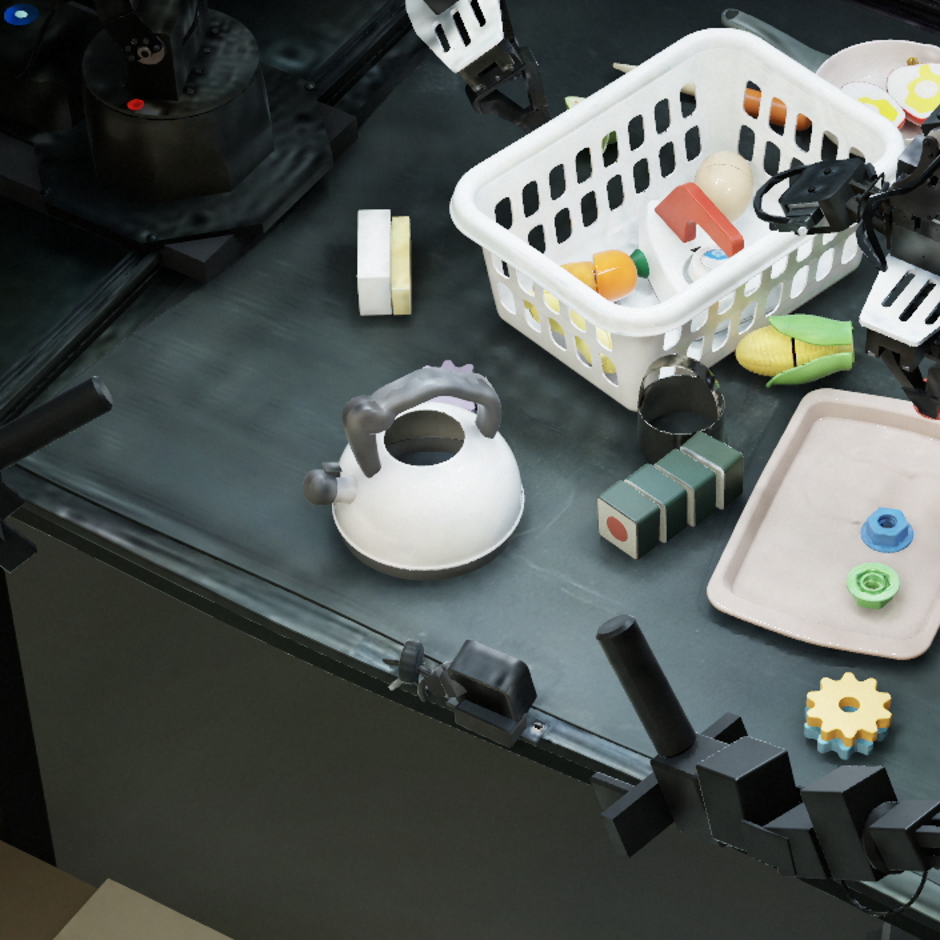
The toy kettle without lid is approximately 0.13 metres in width.
